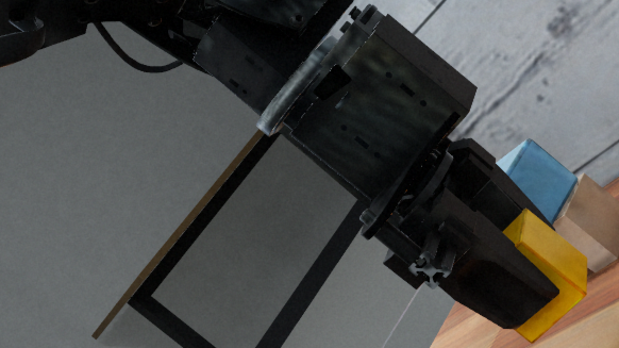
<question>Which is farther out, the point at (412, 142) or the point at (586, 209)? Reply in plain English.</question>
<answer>Probably the point at (586, 209).</answer>
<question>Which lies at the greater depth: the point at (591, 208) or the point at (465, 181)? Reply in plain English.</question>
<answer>It's the point at (591, 208).</answer>
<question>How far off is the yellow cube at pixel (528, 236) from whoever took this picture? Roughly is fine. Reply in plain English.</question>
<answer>I'd say 14in.</answer>
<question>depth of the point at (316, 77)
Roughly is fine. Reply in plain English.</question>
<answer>About 14in from the camera.</answer>
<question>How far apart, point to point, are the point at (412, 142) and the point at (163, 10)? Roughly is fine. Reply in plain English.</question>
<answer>It's about 4in.</answer>
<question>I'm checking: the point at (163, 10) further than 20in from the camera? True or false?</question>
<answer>False</answer>
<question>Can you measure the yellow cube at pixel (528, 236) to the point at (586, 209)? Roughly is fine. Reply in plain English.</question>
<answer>Straight line: 4in.</answer>
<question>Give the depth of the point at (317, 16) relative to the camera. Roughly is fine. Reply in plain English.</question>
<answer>Maybe 14in.</answer>
